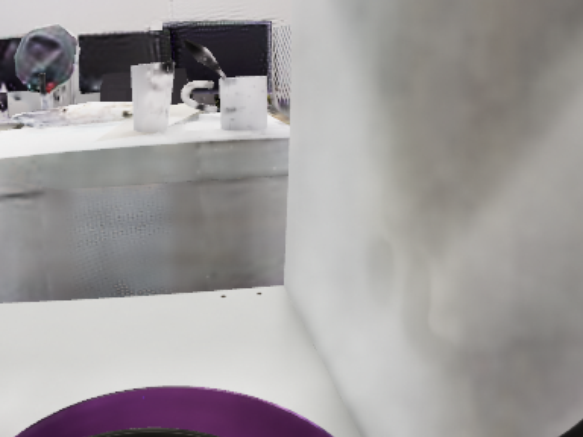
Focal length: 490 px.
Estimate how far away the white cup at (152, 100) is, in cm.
68.9
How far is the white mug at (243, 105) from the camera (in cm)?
65.6
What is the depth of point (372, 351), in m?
0.254
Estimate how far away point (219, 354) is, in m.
0.351
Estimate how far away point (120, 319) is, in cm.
39.4
